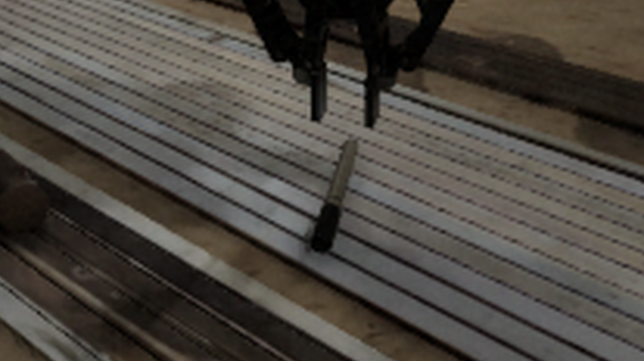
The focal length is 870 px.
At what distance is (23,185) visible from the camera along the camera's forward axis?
22.46 inches

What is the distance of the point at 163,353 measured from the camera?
48.7 centimetres

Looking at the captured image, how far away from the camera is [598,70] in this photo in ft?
2.842

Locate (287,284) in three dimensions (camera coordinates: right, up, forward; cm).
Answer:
(-2.3, -6.7, 55.7)

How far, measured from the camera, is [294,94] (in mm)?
783

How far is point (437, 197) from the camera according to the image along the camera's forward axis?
2.083 feet

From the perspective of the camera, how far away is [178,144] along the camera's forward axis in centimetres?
70.1

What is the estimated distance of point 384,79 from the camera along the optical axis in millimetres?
581

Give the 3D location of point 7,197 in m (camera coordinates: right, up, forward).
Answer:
(-0.211, -0.011, 0.565)

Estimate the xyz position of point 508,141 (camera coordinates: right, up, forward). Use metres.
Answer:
(0.143, 0.029, 0.715)

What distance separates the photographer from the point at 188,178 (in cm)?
65.7

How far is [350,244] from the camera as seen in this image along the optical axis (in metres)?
0.585
